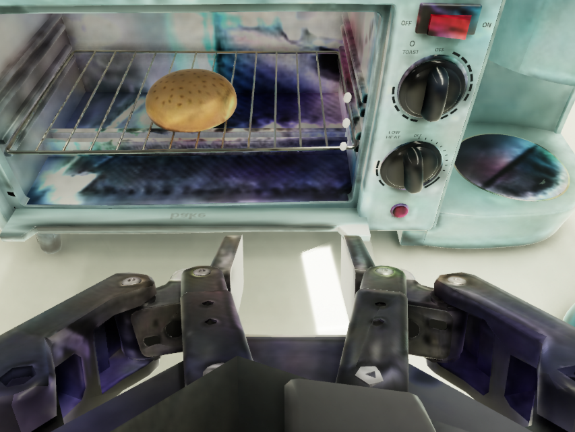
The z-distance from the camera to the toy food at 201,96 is 32.6 centimeters.
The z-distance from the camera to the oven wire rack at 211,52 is 42.1 centimeters.
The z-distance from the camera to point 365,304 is 10.4 centimeters.
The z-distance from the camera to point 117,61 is 43.2 centimeters.
